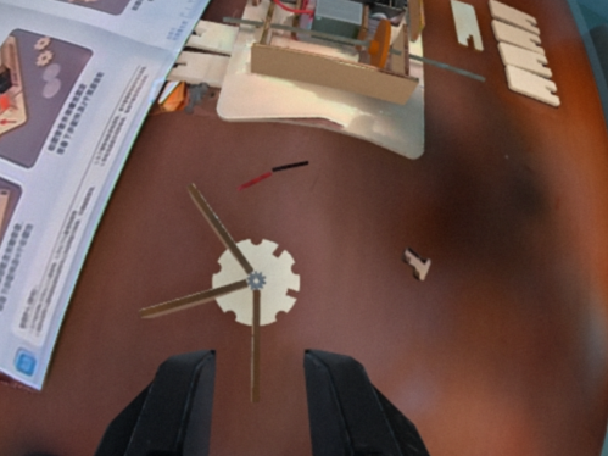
### How far apart are the fingertips and the partly assembled paddle wheel near (255, 299)?
about 0.8 inches

### Is the target, the spot at pixel (607, 46), left or right of where the fingers are?
right

### Project the fingertip-to-pale wooden boat model near (330, 65) vector onto the approach axis: how long is it?
about 1.9 inches

### Please state the horizontal and vertical adjustment that aligns the gripper's axis with the pale wooden boat model near (330, 65).
right 1.0 inches and up 3.4 inches

### What lateral correction lines the TCP up with the spot at pixel (190, 110)?
left 1.0 inches

